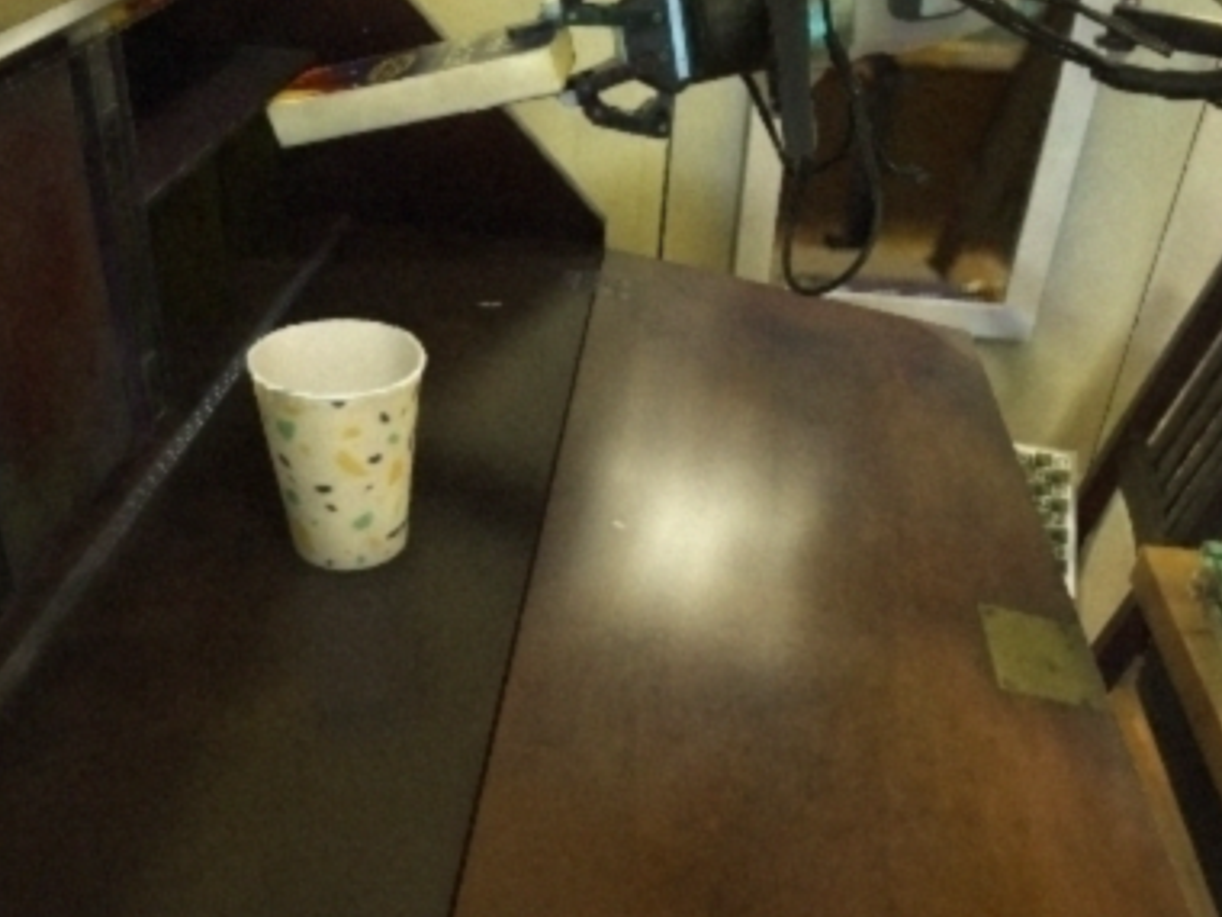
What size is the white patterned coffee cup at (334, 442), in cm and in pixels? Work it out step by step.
Real size ≈ 13.2 cm
Edge pixels: (334, 318), (334, 568)
Size in pixels = 568 - 318 = 250 px
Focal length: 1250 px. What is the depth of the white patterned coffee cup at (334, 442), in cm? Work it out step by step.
Distance = focal length × real size / size in pixels = 1250 × 13.2 / 250 = 66.0 cm
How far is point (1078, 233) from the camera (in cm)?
152.0
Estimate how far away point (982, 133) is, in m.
1.44
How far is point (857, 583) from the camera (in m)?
0.74
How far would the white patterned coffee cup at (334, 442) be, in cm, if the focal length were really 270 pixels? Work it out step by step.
Distance = focal length × real size / size in pixels = 270 × 13.2 / 250 = 14.3 cm
